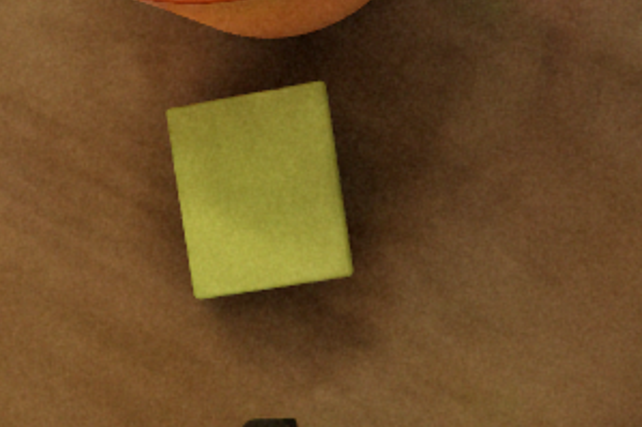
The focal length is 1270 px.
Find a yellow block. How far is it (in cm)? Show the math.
Pixel: (243, 170)
Endpoints: (245, 94), (274, 287)
Span in pixels = √((274 - 245)² + (287 - 94)²) = 195 px
Physical span ≈ 3.4 cm
Depth = focal length × physical span / span in pixels = 1270 × 3.4 / 195 = 22.1 cm
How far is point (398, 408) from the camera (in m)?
0.248
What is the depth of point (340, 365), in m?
0.249
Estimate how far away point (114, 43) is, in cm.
25.3
